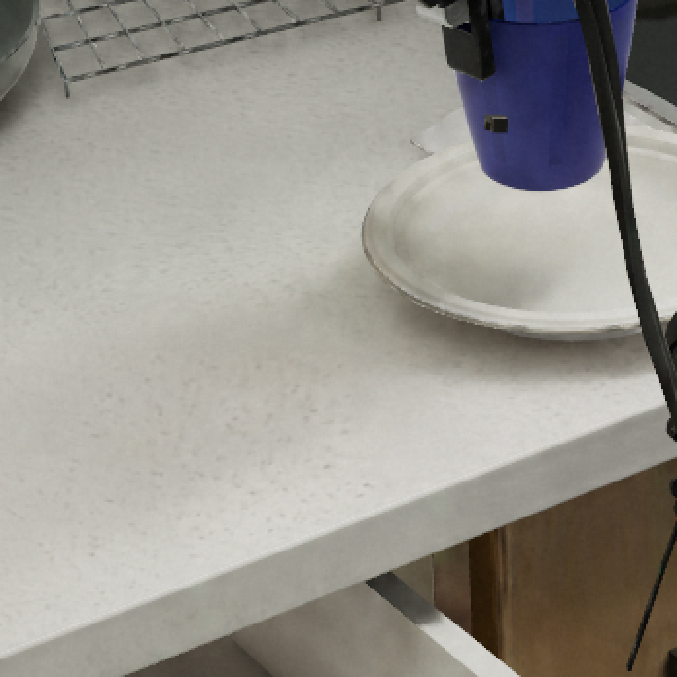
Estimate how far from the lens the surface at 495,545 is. The surface at 495,545 sits about 117.5 centimeters away.
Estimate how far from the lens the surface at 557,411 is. The surface at 557,411 sits about 115.9 centimeters away.
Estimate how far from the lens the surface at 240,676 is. The surface at 240,676 sits about 129.2 centimeters away.
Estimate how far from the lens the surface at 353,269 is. The surface at 353,269 sits about 127.4 centimeters away.
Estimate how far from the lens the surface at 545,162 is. The surface at 545,162 sits about 116.6 centimeters away.
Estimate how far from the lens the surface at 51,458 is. The surface at 51,458 sits about 114.9 centimeters away.
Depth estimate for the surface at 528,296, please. It's about 121.7 centimeters away.
